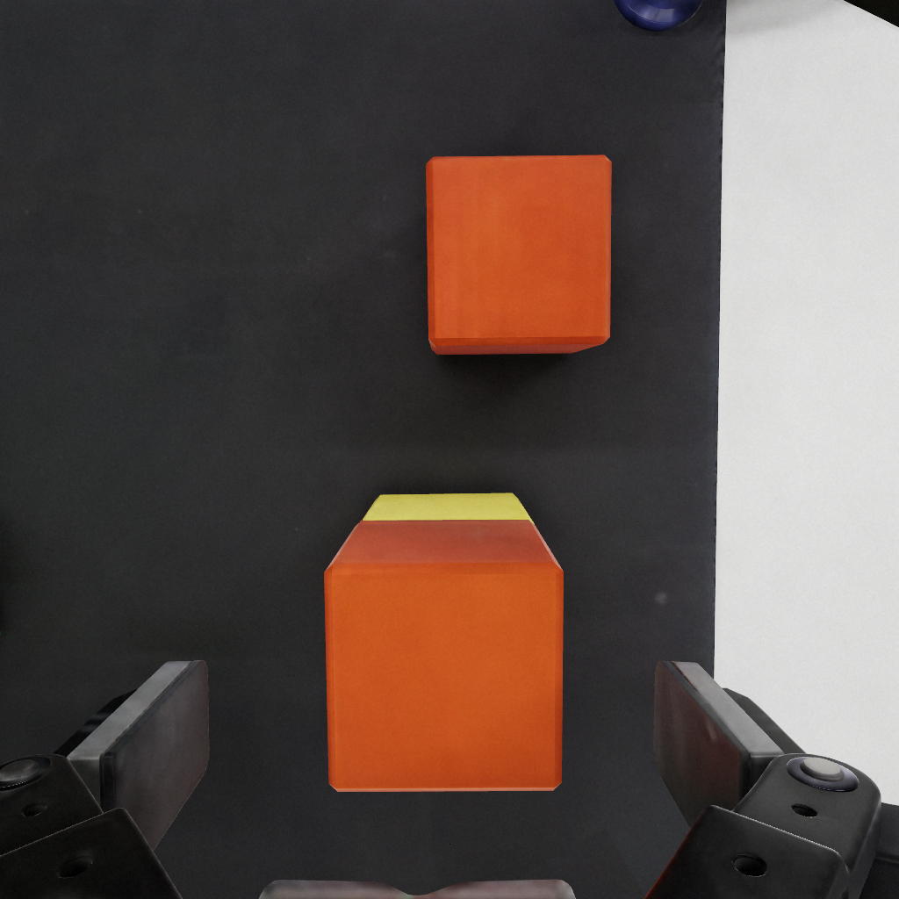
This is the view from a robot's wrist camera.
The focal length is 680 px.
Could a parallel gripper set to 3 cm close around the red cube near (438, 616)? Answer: Nope.
